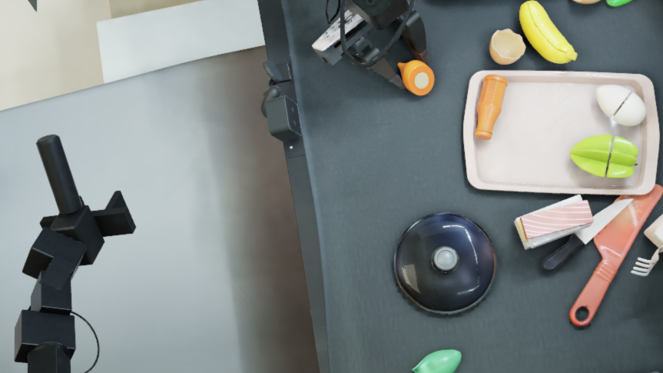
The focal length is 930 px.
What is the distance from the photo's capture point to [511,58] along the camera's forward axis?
1114mm

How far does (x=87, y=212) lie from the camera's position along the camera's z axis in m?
0.953

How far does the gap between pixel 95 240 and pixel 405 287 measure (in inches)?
14.23

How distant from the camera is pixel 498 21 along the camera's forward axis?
116.1cm

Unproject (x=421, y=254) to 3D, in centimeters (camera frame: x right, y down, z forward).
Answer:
(10.5, 8.0, 109.0)

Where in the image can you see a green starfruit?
(618, 169)

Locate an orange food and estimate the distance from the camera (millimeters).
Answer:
(413, 81), 1128 millimeters

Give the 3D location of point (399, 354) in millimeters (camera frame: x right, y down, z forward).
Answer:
(79, 196, 1086)

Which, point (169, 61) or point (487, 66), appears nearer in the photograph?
point (487, 66)

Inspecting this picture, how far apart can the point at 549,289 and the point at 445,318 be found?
126mm

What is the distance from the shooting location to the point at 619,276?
1085mm

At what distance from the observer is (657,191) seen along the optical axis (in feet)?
3.606

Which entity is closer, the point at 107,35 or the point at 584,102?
the point at 584,102

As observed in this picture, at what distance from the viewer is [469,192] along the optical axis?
111.9 cm

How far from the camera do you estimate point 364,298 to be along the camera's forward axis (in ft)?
3.619

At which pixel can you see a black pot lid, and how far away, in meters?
[433, 258], 1.086 meters

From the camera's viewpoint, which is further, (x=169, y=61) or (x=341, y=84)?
(x=169, y=61)

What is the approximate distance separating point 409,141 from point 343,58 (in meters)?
0.136

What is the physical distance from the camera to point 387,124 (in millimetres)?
1145

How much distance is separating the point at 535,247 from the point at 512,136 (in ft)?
0.476

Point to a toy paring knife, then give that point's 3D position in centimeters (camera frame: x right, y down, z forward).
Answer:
(574, 239), at (28.2, 6.2, 108.4)

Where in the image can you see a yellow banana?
(551, 48)

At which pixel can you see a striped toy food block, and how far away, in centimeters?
(550, 218), 103.9 centimeters
